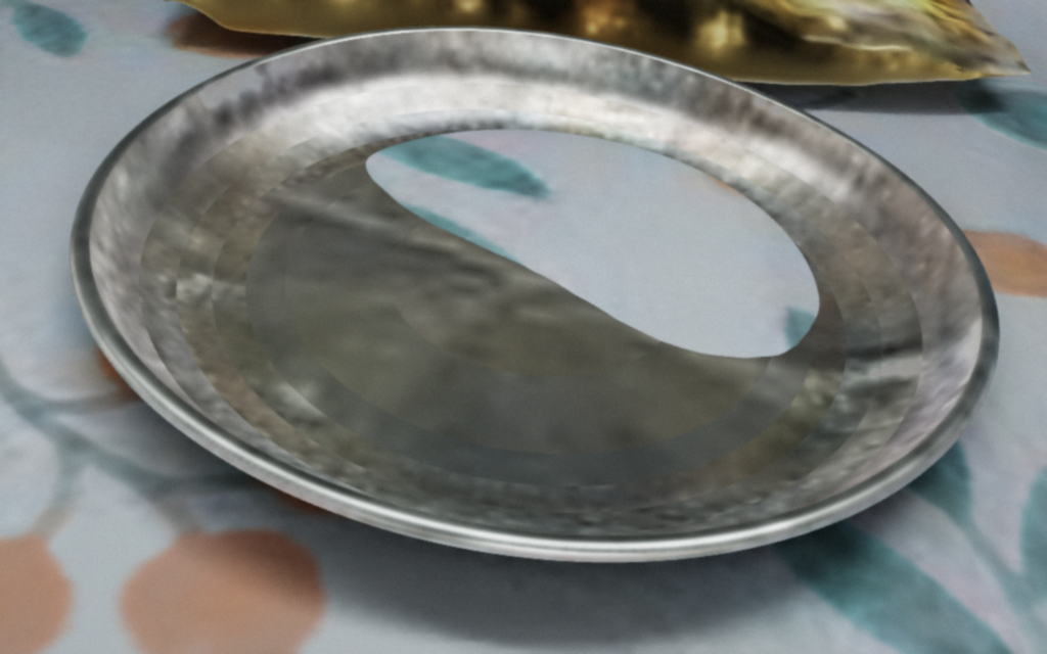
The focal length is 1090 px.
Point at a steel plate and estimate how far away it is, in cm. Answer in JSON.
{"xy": [260, 197], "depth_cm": 19.0}
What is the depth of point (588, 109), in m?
0.223
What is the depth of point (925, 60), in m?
0.239
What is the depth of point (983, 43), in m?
0.252
